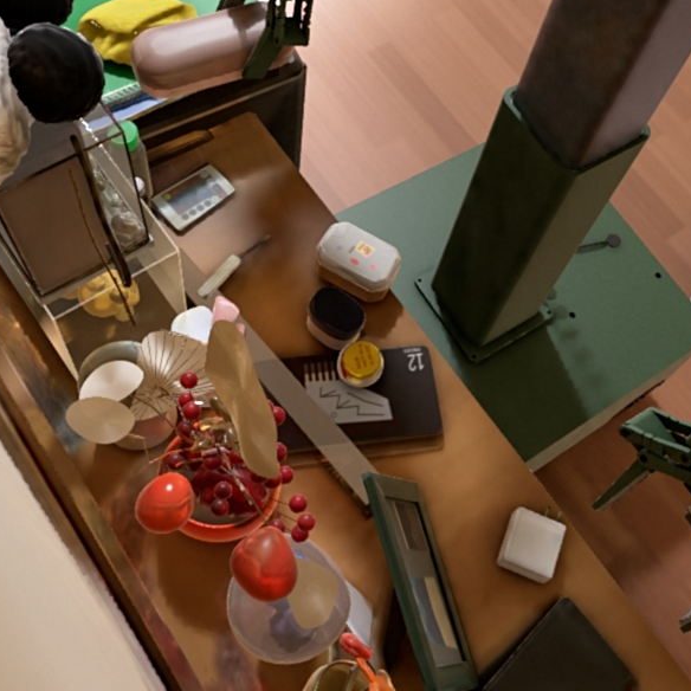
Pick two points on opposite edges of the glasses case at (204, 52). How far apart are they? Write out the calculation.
Actual size ≈ 6.9 cm
Opposite edges: (195, 17), (213, 86)
Apparent size = √((213 − 195)² + (86 − 17)²) = 71 px
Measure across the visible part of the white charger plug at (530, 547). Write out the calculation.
Actual size ≈ 5.9 cm
Opposite edges: (522, 574), (541, 516)
Apparent size = √((541 − 522)² + (574 − 516)²) = 61 px
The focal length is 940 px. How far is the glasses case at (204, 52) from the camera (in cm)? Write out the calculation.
Depth = focal length × actual size ÷ apparent size = 940 × 6.9 ÷ 71 = 91.4 cm
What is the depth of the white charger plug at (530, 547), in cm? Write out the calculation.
Depth = focal length × actual size ÷ apparent size = 940 × 5.9 ÷ 61 = 90.9 cm
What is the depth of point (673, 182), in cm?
225.8
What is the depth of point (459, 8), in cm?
240.8
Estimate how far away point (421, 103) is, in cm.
223.7
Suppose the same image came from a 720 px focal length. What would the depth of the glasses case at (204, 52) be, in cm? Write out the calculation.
Depth = focal length × actual size ÷ apparent size = 720 × 6.9 ÷ 71 = 70.0 cm
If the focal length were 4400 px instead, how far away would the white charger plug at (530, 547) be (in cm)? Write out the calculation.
Depth = focal length × actual size ÷ apparent size = 4400 × 5.9 ÷ 61 = 425.6 cm
